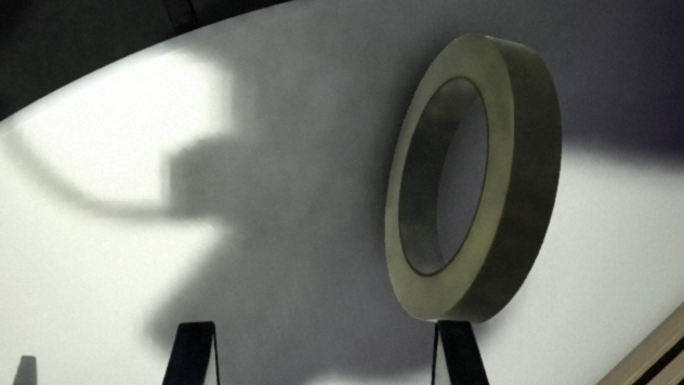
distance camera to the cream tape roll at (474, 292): 25.0 centimetres
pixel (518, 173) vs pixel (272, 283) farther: pixel (272, 283)
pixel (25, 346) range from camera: 33.6 centimetres
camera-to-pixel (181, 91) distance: 31.2 centimetres
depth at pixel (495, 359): 39.4 centimetres
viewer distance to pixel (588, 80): 35.0 centimetres
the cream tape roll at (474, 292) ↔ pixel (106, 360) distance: 19.2 centimetres
